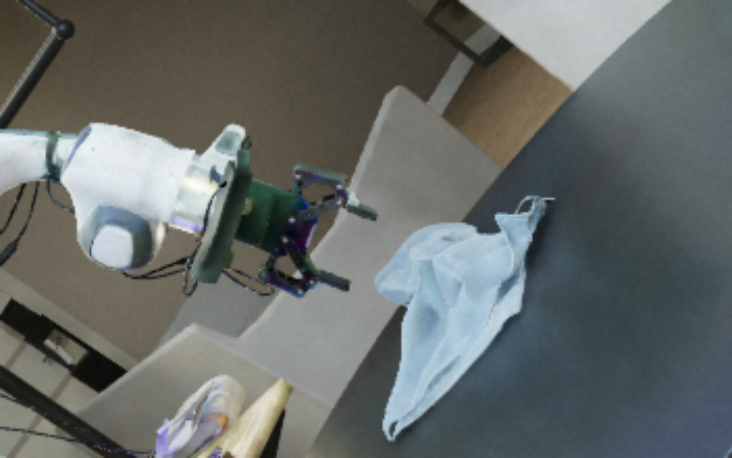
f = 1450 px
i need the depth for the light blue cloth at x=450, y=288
1.56 m
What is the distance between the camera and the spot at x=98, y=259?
1.70 m
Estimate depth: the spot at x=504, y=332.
1.46 m
